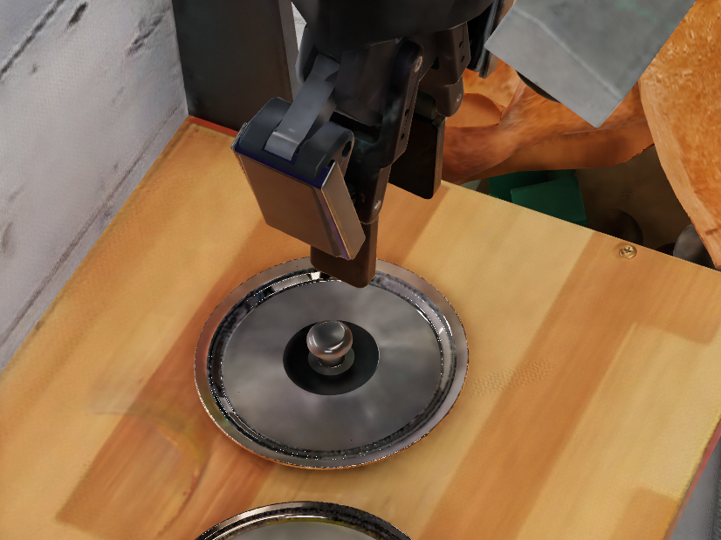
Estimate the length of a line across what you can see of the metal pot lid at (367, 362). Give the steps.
Actual span ≈ 10.1 cm
Opposite edges: (193, 362), (468, 362)
Apparent span = 468 − 193 = 275 px
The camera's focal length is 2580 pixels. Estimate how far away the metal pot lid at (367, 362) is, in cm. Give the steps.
Distance = focal length × actual span / apparent span = 2580 × 10.1 / 275 = 94.8 cm
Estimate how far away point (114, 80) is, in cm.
96.3
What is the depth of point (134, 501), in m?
0.910
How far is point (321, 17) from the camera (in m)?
0.752
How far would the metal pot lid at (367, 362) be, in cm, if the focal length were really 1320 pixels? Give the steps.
Distance = focal length × actual span / apparent span = 1320 × 10.1 / 275 = 48.5 cm
